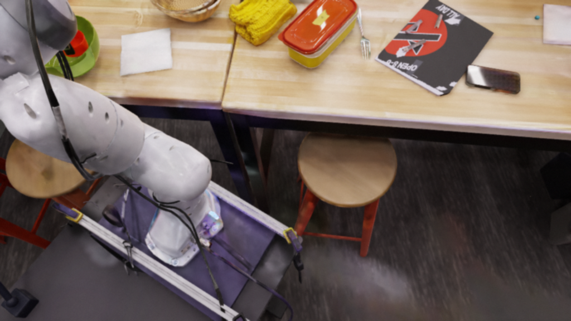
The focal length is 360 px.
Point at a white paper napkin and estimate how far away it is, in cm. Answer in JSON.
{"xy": [152, 53], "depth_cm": 104.3}
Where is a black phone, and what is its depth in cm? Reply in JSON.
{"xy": [506, 77], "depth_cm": 95.5}
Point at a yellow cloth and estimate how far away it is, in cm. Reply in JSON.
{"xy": [259, 16], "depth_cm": 103.0}
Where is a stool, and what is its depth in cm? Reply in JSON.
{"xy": [364, 175], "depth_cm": 120.6}
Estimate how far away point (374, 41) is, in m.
1.042
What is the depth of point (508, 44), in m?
1.019
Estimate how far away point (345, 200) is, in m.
1.168
